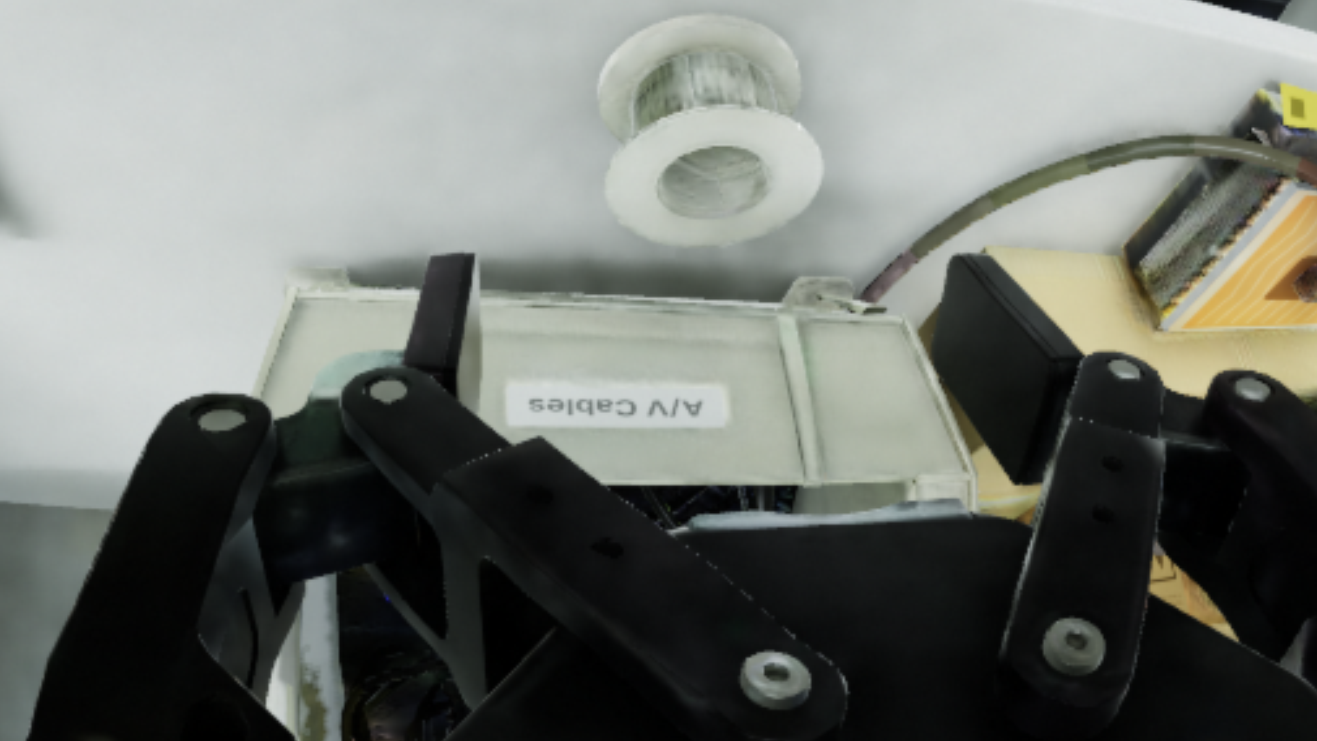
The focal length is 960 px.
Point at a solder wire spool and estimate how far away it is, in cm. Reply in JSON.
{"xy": [679, 147], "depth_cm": 22.0}
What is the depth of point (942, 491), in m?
0.26
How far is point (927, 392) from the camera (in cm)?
27.5
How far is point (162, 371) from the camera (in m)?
0.37
